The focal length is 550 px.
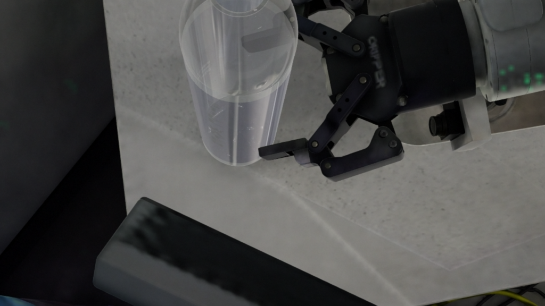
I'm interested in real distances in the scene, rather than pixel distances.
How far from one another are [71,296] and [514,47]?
4.026ft

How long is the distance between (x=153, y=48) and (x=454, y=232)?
0.351 m

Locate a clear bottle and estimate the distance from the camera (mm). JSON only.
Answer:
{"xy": [240, 91], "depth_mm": 326}

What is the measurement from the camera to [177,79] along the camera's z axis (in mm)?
550

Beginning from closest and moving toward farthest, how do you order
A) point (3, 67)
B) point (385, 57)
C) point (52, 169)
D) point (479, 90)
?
point (385, 57)
point (479, 90)
point (3, 67)
point (52, 169)

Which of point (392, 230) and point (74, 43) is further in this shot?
point (74, 43)

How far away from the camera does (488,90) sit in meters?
0.381

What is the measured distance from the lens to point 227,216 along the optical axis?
51.8cm

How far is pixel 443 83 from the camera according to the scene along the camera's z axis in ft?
1.210

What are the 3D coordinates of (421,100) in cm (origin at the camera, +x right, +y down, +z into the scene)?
(10.4, -3.7, 38.2)

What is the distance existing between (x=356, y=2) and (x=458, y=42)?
0.086 m

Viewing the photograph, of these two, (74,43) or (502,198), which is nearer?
(502,198)

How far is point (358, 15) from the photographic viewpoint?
41.3 cm

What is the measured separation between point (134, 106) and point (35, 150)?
61.6 cm

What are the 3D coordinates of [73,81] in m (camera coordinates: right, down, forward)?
(-0.375, -0.135, 1.032)

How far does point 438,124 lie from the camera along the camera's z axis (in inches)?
17.66

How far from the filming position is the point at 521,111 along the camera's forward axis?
725mm

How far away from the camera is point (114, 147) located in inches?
55.43
